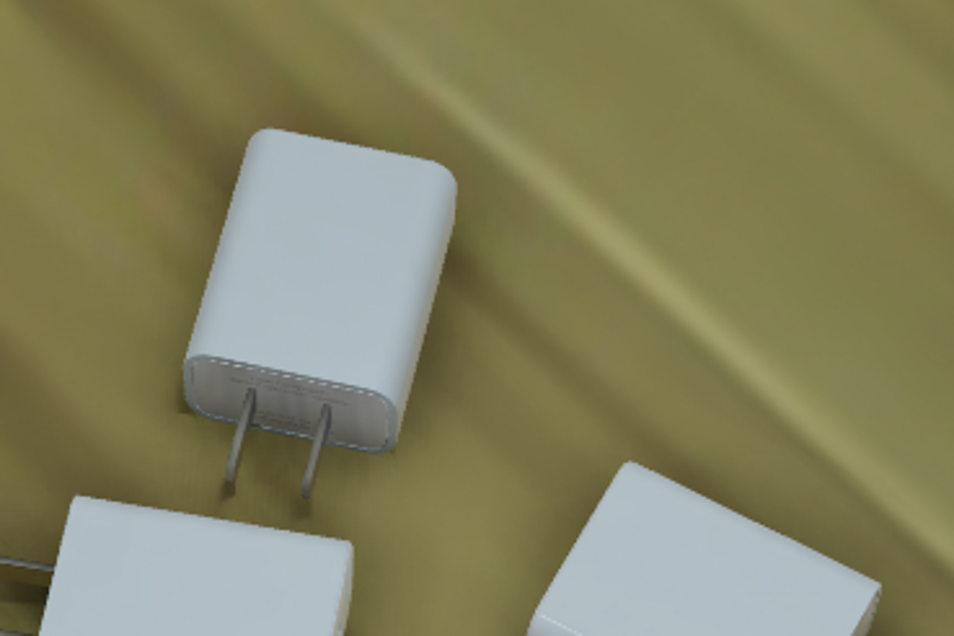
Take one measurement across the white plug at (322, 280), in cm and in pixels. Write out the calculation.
Actual size ~ 5.0 cm
Endpoints: (282, 434), (358, 145)
Size in pixels = sqrt((358 - 282)**2 + (434 - 145)**2) = 299 px
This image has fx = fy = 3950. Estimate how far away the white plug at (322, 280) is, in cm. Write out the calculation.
Depth = focal length * actual size / size in pixels = 3950 * 5.0 / 299 = 66.1 cm
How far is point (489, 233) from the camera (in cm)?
68.3
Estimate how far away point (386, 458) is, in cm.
66.2
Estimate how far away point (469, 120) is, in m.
0.695
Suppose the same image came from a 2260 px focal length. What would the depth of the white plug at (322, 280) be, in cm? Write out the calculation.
Depth = focal length * actual size / size in pixels = 2260 * 5.0 / 299 = 37.8 cm
